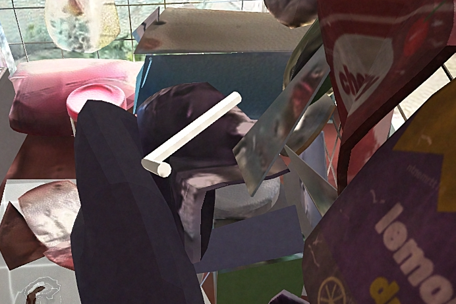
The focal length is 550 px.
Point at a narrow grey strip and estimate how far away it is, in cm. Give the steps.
Position in the image: (269, 144)
Opposite edges: (241, 175), (320, 46)
Apparent size = sqrt((320 - 241)**2 + (175 - 46)**2) = 151 px
Physical size ~ 8.3 cm
Depth = focal length * physical size / apparent size = 550 * 8.3 / 151 = 30.2 cm
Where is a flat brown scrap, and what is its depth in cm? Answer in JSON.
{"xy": [9, 234], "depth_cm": 71.0}
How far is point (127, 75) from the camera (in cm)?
82.8
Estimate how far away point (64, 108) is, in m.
0.795
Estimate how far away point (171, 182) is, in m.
0.340
